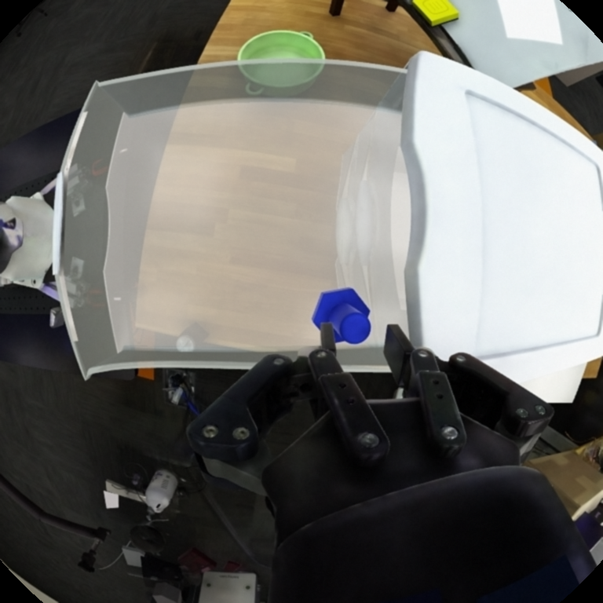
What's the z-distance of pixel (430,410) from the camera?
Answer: 3.0 in.
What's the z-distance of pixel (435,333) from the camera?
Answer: 6.4 in.
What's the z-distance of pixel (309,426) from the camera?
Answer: 50.5 in.
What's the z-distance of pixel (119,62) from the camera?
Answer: 35.5 in.
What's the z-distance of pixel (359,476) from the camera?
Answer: 2.5 in.
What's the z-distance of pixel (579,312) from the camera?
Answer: 7.2 in.
